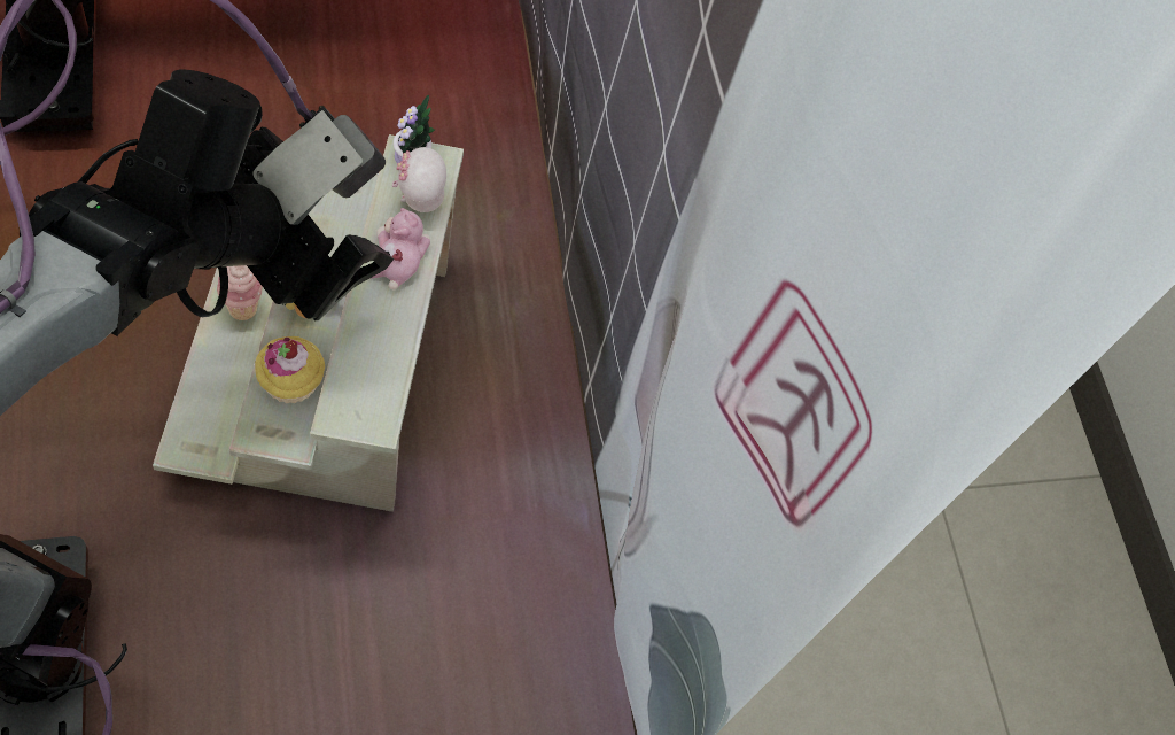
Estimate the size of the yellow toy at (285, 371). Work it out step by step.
True span ≈ 5.3 cm
Opposite edges: (266, 391), (313, 344)
Apparent span = sqrt((313 - 266)^2 + (391 - 344)^2) = 66 px
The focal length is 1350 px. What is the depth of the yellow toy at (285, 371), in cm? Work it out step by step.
Distance from the camera = focal length * true span / apparent span = 1350 * 5.3 / 66 = 108.4 cm
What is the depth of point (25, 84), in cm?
127.7
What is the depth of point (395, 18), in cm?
144.5
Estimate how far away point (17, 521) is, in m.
1.125
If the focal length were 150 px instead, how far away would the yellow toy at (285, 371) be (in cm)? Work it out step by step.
Distance from the camera = focal length * true span / apparent span = 150 * 5.3 / 66 = 12.0 cm
